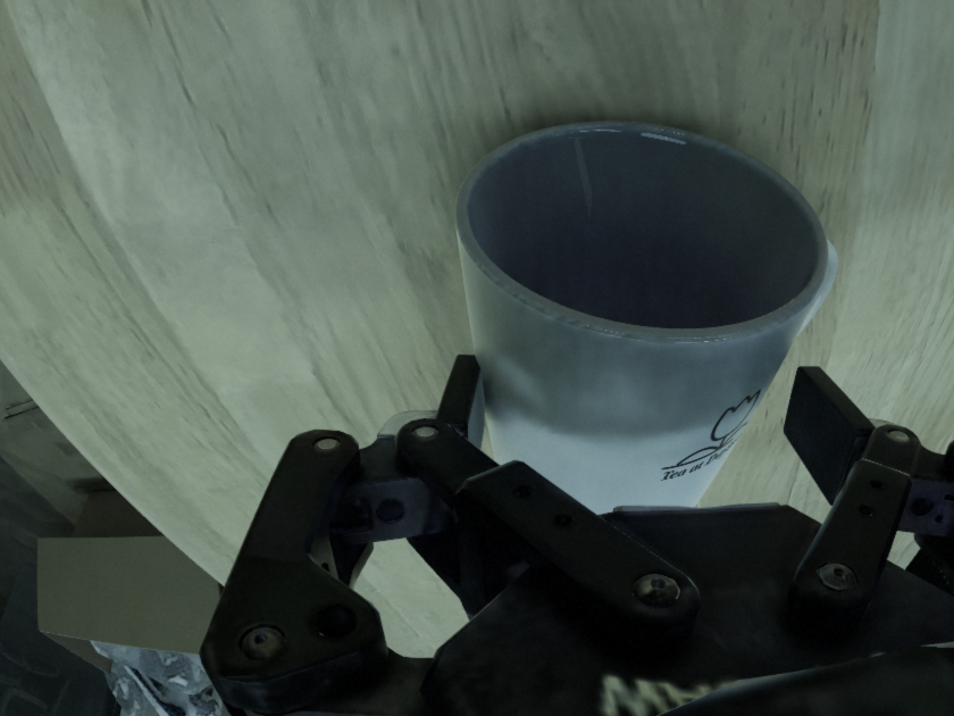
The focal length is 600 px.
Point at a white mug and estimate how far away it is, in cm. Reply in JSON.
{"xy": [664, 269], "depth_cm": 18.4}
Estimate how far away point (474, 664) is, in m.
0.07
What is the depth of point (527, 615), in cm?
7.3
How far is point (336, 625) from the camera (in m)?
0.07
